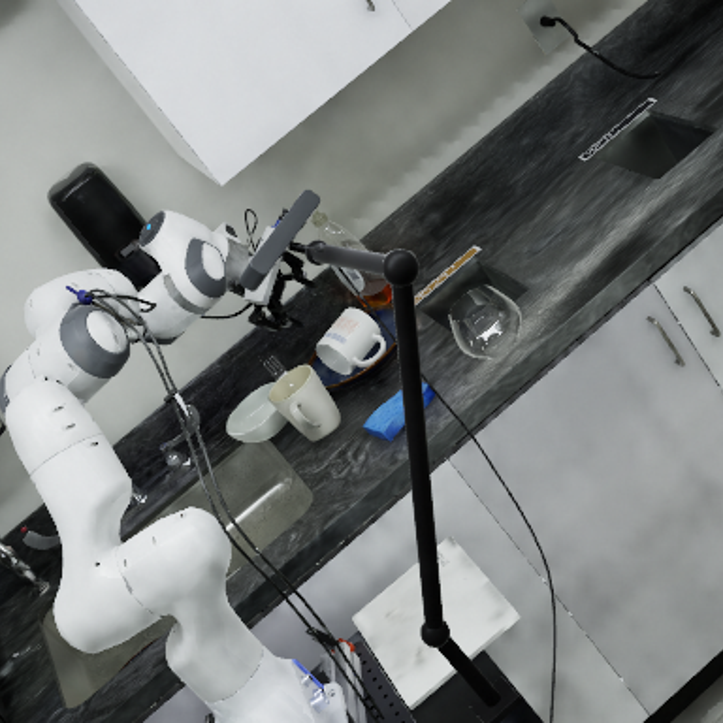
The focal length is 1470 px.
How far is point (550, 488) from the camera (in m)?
2.500
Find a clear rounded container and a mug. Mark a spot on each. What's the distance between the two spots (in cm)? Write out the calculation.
Clear rounded container: at (482, 311), depth ≈ 239.2 cm
Mug: at (296, 405), depth ≈ 250.7 cm
Difference across the image ≈ 35.3 cm
Depth difference = 250.7 − 239.2 = 11.5 cm
Distance = √(difference across the image² + depth difference²) = √(35.3² + 11.5²) = 37.1 cm
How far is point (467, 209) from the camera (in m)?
2.954
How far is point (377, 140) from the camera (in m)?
2.857
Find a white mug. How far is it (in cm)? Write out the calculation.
Pixel: (358, 334)
Opposite edges: (329, 367), (374, 322)
Apparent size = √((374 − 329)² + (367 − 322)²) = 64 px
Actual size ≈ 12.1 cm
Depth = focal length × actual size ÷ apparent size = 1470 × 12.1 ÷ 64 = 277.9 cm
